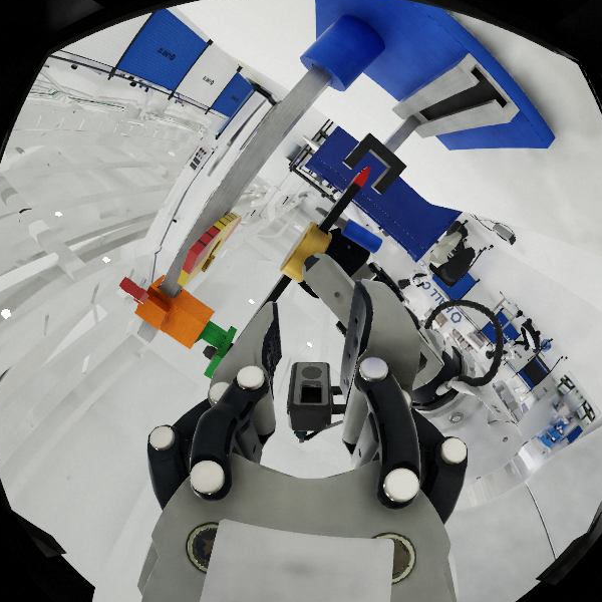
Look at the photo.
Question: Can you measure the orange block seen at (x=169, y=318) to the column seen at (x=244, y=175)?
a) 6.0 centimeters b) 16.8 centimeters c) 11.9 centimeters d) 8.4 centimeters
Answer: c

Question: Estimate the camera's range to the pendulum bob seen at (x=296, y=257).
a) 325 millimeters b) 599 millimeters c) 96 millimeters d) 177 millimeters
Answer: d

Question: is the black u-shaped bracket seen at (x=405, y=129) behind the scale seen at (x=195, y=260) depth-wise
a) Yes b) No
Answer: a

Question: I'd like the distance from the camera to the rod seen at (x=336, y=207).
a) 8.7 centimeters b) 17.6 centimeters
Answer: b

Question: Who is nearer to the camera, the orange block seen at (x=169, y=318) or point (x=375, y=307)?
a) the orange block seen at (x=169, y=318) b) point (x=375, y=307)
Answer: b

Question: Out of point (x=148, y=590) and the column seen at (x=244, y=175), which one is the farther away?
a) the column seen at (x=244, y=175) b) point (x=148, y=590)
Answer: a

